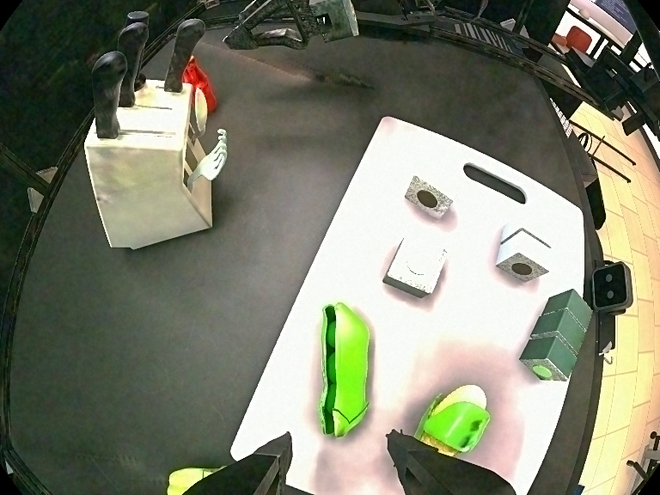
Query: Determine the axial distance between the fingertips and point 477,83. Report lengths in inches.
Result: 8.5
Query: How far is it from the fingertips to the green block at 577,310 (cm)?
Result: 20.8
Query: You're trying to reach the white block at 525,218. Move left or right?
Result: right
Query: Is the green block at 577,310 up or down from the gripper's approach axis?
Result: up
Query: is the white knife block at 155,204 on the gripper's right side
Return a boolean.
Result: False
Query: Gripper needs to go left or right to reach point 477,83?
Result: right
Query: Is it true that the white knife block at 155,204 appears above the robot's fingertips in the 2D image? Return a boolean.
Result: True
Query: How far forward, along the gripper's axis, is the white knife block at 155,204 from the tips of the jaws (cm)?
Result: 6.0
